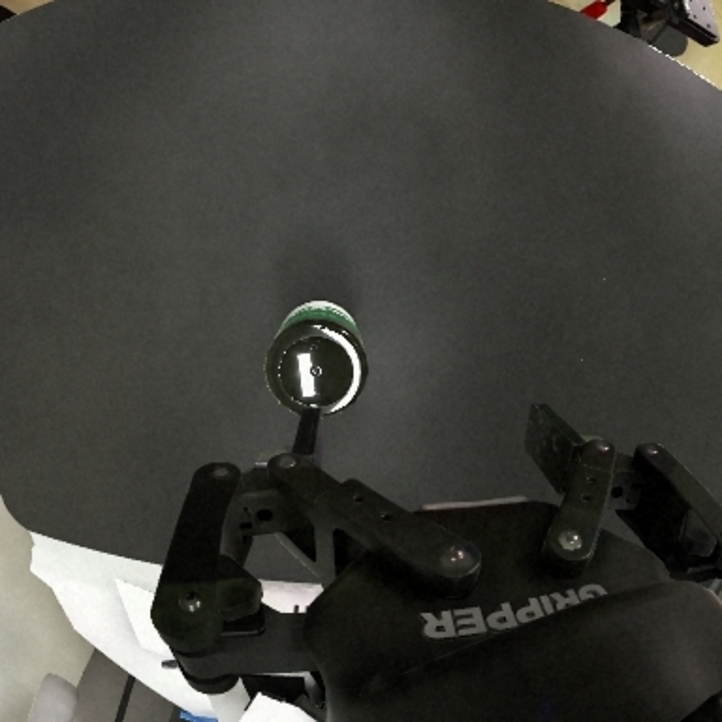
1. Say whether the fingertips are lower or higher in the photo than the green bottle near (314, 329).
lower
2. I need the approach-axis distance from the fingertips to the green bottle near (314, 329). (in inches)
2.9 inches
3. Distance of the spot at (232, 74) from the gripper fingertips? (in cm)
32.4 centimeters
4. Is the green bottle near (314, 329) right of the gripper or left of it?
left
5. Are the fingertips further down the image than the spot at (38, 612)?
no
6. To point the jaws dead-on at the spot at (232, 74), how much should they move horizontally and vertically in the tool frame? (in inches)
left by 5.2 inches; up by 8.8 inches
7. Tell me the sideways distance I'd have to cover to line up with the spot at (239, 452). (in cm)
left by 13.8 centimeters
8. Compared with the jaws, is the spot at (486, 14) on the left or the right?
right
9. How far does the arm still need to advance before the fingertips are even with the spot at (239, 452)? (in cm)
18.6 centimeters
